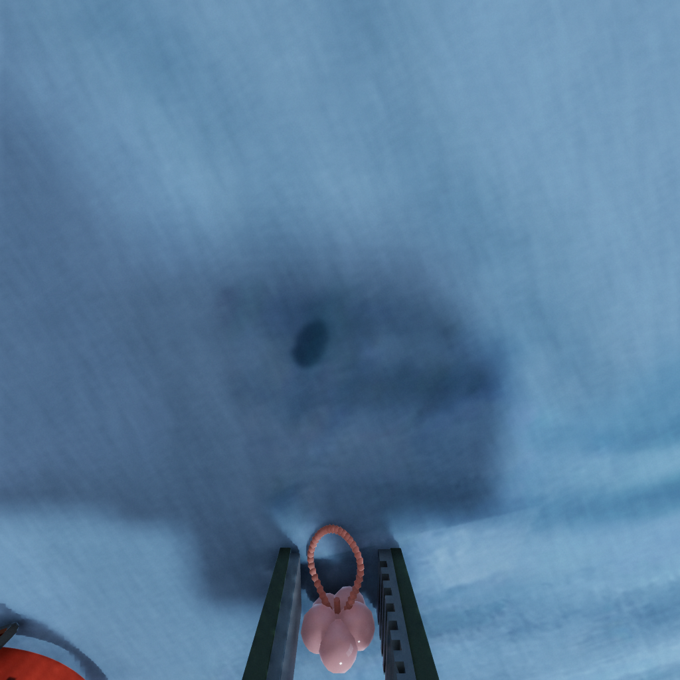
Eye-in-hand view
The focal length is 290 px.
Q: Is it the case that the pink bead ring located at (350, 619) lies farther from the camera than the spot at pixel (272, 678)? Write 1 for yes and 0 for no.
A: 1
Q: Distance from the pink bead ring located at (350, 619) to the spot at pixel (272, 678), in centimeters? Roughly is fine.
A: 3 cm.
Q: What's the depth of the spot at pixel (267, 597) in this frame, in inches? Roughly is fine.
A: 3 in.
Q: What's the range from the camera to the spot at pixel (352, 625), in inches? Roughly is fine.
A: 3 in.
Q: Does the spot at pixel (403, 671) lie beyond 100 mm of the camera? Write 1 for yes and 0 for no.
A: 0
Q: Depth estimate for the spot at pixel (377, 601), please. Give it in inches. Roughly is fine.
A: 4 in.
